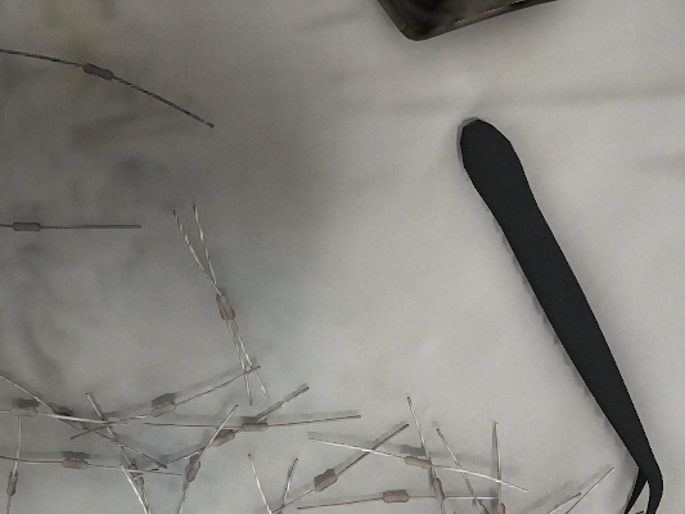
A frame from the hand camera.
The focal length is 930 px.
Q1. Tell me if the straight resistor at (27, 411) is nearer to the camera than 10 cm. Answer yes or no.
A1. No.

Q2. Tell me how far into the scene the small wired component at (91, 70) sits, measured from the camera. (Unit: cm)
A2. 20.7 cm.

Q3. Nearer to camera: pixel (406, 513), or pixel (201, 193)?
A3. Pixel (201, 193).

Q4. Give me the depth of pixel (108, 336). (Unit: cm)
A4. 23.6 cm.

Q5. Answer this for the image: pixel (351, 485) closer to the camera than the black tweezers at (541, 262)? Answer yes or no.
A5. No.

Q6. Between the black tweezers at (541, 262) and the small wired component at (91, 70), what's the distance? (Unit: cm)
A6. 11.2 cm.

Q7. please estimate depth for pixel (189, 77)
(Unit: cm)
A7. 21.0 cm.

